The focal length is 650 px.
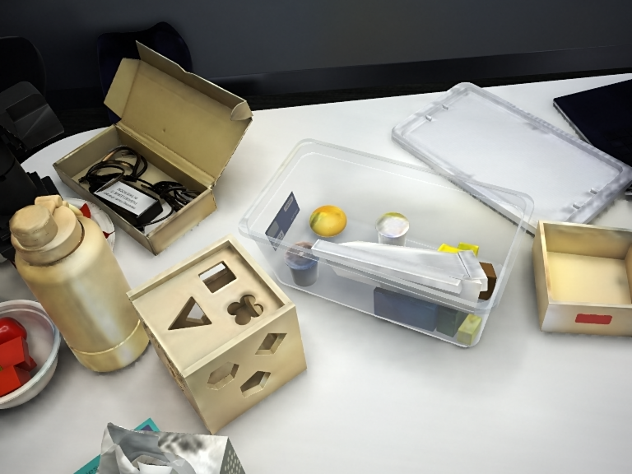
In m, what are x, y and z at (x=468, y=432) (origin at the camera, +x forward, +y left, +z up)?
(0.736, -0.174, -0.222)

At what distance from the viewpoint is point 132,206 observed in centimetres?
98.5

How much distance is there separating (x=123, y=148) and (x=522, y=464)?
30.83 inches

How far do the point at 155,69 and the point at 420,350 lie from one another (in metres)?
0.626

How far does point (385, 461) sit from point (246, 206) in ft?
1.476

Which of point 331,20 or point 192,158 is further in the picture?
point 331,20

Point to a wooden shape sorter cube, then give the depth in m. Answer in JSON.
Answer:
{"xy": [240, 377], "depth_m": 0.723}

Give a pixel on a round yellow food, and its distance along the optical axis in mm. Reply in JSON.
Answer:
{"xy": [320, 221], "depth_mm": 926}

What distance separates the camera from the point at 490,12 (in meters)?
2.243

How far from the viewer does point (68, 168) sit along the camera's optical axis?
3.511ft

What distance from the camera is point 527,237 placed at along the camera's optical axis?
0.916 meters

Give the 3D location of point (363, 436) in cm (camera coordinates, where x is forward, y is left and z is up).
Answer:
(74.4, -5.4, -22.9)

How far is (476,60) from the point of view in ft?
7.810

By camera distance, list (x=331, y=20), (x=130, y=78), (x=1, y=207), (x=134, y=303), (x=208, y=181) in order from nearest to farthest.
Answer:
(x=134, y=303) < (x=1, y=207) < (x=208, y=181) < (x=130, y=78) < (x=331, y=20)

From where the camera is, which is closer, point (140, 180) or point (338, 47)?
point (140, 180)

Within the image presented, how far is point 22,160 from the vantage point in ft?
4.952

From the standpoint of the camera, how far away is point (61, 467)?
2.466 ft

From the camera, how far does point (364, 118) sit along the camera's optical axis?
1122mm

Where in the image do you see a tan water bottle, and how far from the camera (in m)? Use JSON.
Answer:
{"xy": [90, 321], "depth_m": 0.746}

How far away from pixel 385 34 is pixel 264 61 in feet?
1.478

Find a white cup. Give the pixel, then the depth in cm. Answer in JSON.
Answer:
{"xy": [390, 225], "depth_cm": 86.9}
